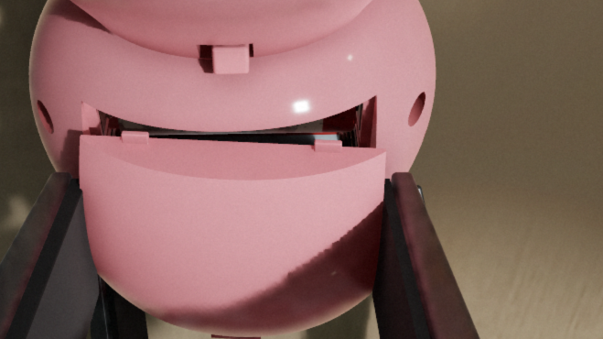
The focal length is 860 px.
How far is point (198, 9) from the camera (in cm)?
13.4
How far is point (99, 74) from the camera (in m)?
0.168
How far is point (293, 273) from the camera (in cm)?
16.2
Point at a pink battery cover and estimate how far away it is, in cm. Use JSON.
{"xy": [176, 198], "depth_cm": 15.7}
